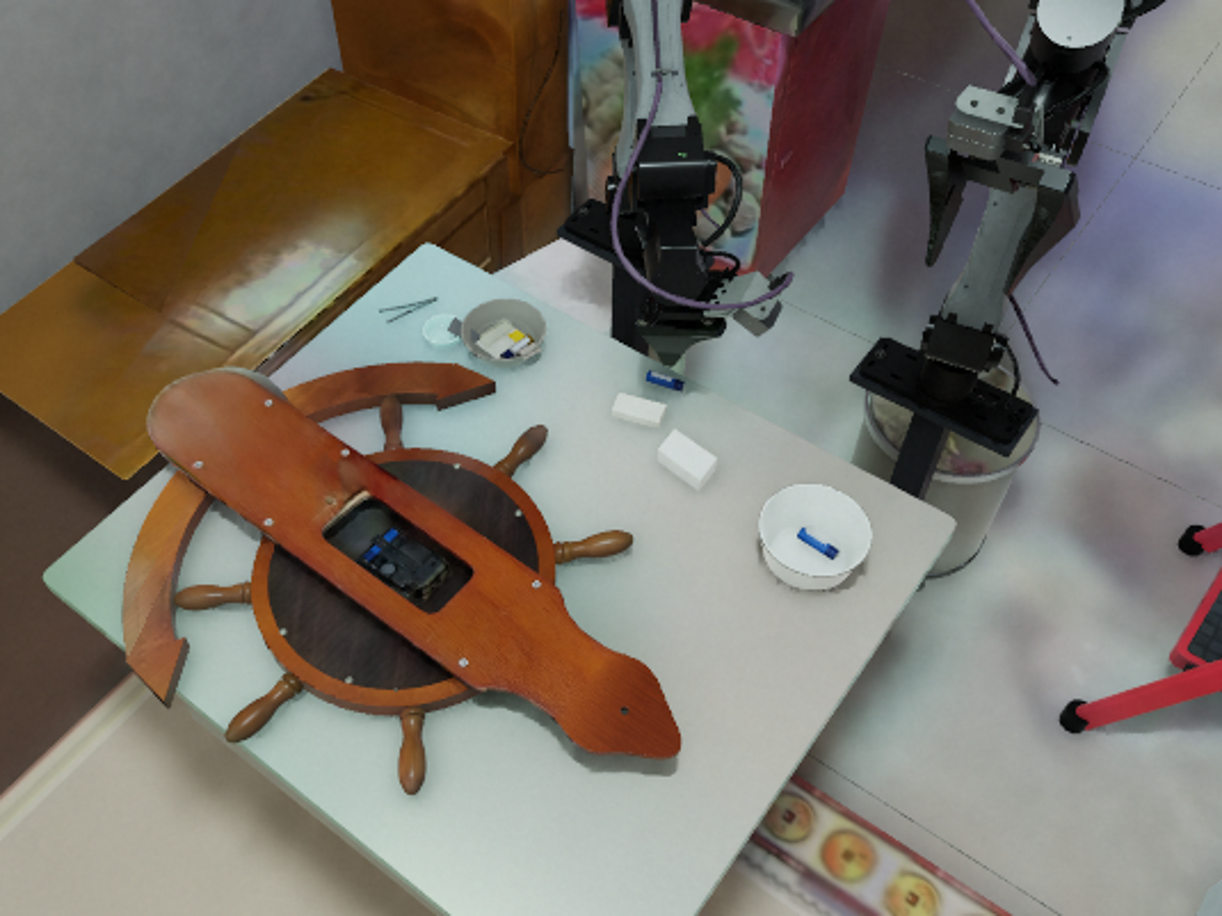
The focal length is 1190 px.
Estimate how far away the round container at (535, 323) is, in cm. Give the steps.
Actual size: about 10.9 cm
Edge pixels: (461, 333), (545, 333)
Size in pixels = 545 - 461 = 84 px
Depth = focal length * actual size / size in pixels = 1190 * 10.9 / 84 = 154.4 cm
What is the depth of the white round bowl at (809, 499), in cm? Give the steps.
Actual size: about 12.1 cm
Edge pixels: (758, 535), (871, 535)
Size in pixels = 871 - 758 = 113 px
Depth = focal length * actual size / size in pixels = 1190 * 12.1 / 113 = 127.4 cm
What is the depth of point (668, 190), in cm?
121.5
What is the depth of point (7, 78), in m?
2.029
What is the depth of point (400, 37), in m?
2.106
